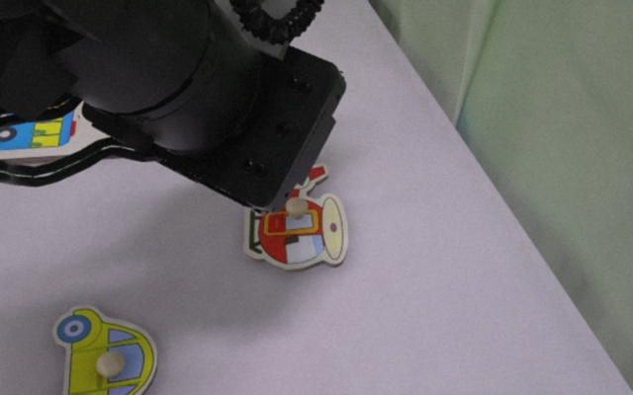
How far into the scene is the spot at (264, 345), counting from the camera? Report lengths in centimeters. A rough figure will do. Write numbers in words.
Thirty-six centimetres
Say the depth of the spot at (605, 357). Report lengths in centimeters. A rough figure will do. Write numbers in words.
Thirty-six centimetres
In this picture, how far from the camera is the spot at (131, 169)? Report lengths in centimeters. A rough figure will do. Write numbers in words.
Forty-four centimetres
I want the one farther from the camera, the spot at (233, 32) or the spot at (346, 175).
The spot at (346, 175)
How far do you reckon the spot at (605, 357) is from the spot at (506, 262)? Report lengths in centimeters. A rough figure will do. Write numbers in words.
Seven centimetres
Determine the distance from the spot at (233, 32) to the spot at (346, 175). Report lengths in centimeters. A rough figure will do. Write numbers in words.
Nineteen centimetres
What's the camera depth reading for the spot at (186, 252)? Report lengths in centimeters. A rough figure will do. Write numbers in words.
Forty centimetres
